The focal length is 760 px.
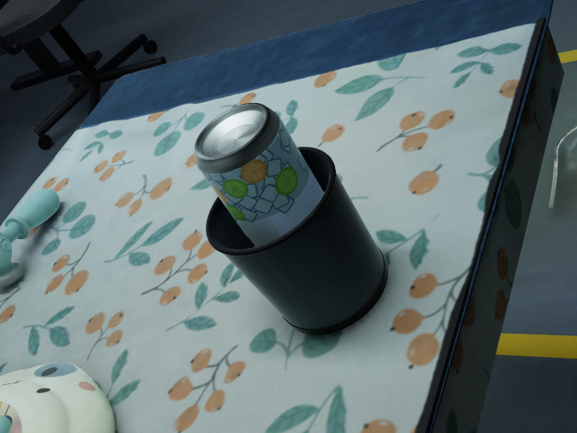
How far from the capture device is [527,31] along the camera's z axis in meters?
0.627

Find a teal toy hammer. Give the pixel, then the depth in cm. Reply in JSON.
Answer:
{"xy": [27, 213], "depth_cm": 78.7}

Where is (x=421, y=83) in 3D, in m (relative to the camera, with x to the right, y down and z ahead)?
(0.114, -0.114, 0.651)

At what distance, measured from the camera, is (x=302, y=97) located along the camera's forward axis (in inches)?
29.05

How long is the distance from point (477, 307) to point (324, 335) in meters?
0.101

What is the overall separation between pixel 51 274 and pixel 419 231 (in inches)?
15.44

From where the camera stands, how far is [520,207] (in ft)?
1.810

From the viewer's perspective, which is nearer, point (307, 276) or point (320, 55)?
point (307, 276)

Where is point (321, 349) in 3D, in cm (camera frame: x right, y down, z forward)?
(2.1, 8.6, 49.2)

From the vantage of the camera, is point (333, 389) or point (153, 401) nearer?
point (333, 389)

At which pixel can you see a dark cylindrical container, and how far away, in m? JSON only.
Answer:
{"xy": [348, 277], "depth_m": 0.471}

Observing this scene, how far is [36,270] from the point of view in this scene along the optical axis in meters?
0.759

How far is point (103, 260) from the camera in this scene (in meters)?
0.709

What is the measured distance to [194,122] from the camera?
81.8 cm

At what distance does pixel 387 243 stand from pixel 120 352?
229 millimetres

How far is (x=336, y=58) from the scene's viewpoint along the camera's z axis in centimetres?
76.6

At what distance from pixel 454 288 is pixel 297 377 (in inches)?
4.50

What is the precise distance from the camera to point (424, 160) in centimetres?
57.5

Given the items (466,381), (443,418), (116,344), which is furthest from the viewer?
(116,344)
